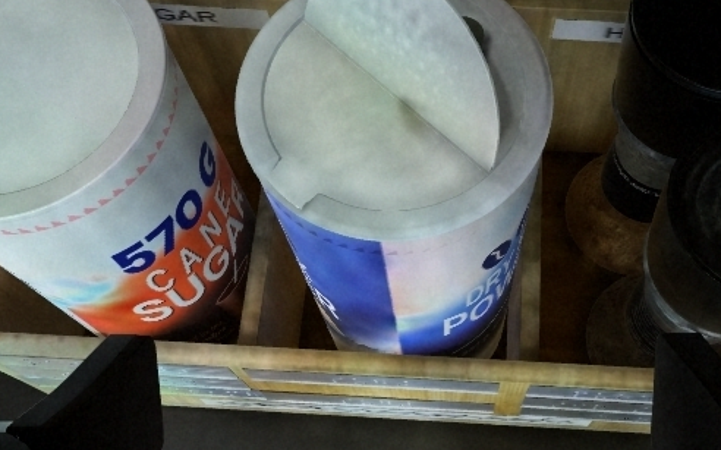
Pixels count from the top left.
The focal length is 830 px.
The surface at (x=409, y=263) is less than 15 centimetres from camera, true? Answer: No.
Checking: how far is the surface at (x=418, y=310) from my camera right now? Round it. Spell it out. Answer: Twenty-four centimetres.
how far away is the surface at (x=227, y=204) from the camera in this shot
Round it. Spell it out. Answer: Twenty-eight centimetres.
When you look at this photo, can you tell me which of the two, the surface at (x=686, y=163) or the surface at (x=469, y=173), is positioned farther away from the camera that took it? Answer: The surface at (x=686, y=163).
